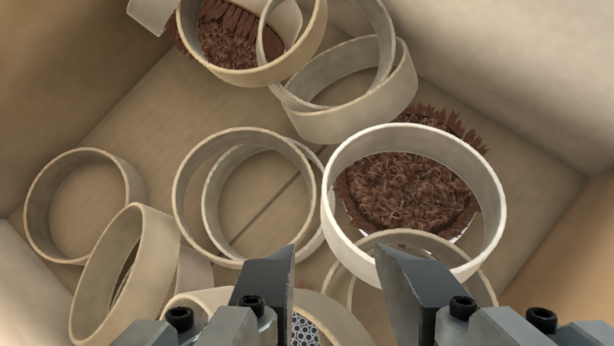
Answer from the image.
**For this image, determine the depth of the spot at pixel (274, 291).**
96 millimetres

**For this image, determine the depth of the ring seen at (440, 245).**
226 millimetres

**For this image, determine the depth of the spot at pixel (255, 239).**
315 millimetres

